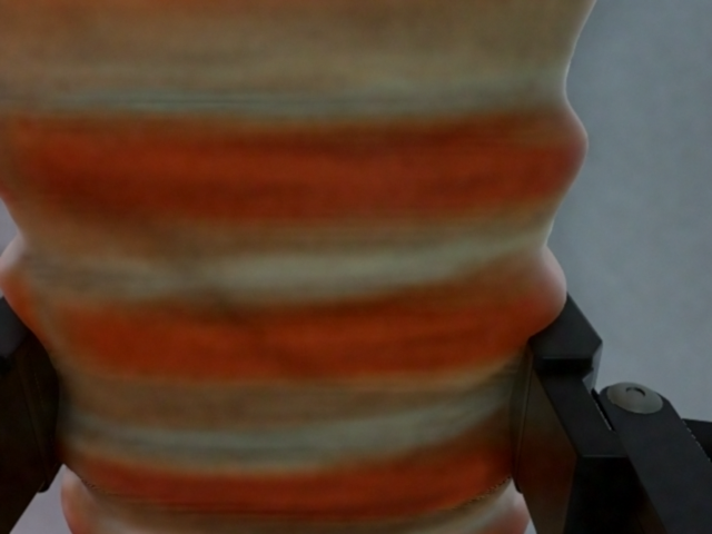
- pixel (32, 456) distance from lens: 6.2 cm
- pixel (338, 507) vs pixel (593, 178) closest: pixel (338, 507)
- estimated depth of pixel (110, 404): 6.3 cm
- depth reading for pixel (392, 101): 5.0 cm
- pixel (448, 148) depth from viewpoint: 5.0 cm
